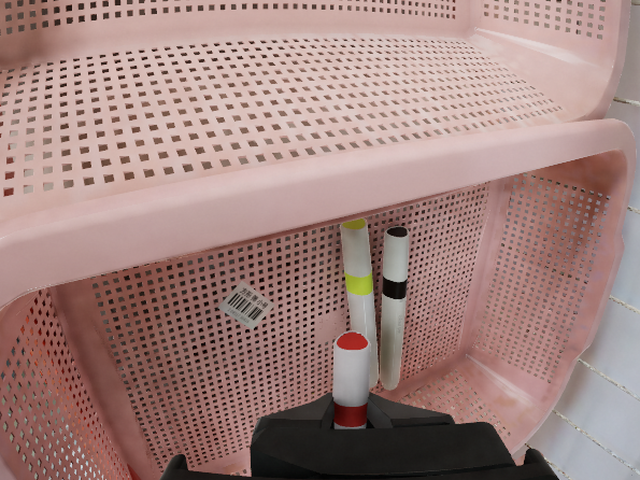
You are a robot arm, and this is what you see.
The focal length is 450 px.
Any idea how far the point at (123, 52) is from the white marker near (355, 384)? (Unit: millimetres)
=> 157
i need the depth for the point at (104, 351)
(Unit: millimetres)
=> 193
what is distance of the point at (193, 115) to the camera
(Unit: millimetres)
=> 130
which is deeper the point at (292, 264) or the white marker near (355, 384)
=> point at (292, 264)
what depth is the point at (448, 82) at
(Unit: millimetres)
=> 186
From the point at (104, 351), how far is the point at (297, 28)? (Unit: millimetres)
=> 176
